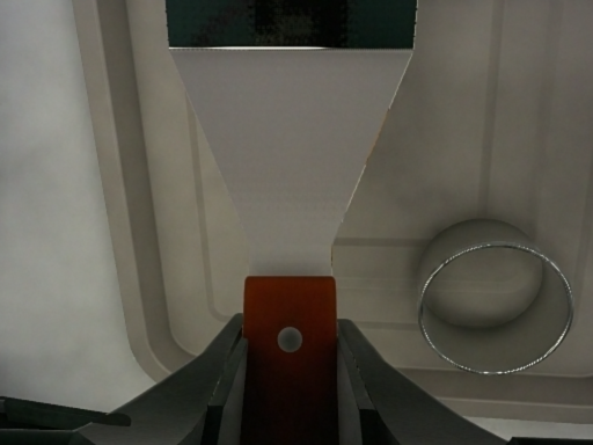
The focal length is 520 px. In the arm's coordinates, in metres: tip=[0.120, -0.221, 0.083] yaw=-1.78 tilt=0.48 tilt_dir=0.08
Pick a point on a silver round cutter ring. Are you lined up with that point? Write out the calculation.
Silver round cutter ring: at (536, 321)
Going straight down, the gripper lands at: (326, 202)
Offset right in the image: about 0.096 m
Offset up in the image: about -0.044 m
Image right, in the arm's axes = (cos(yaw), sin(yaw)) = (cos(-1.78), sin(-1.78)) = (-0.208, -0.978)
Image up, in the arm's axes = (-sin(yaw), cos(yaw)) = (0.978, -0.208)
Move = offset right * image right + offset up * image up = 0.096 * (-0.208, -0.978) + (-0.044) * (0.978, -0.208) = (-0.063, -0.085) m
Goal = tip + move = (0.120, -0.221) + (-0.063, -0.085) = (0.057, -0.306) m
Length of the move = sqrt((-0.063)^2 + (-0.085)^2) = 0.106 m
Lined up (within 0.02 m)? 0.106 >= 0.02, so no
